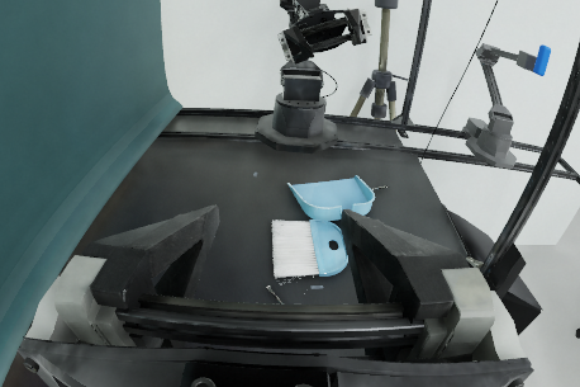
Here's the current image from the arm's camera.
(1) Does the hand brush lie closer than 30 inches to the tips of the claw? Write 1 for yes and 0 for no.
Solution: 1
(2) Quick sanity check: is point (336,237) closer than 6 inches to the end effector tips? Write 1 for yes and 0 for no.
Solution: 0
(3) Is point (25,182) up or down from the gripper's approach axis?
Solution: down
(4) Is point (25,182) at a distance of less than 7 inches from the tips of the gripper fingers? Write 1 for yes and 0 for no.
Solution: 0
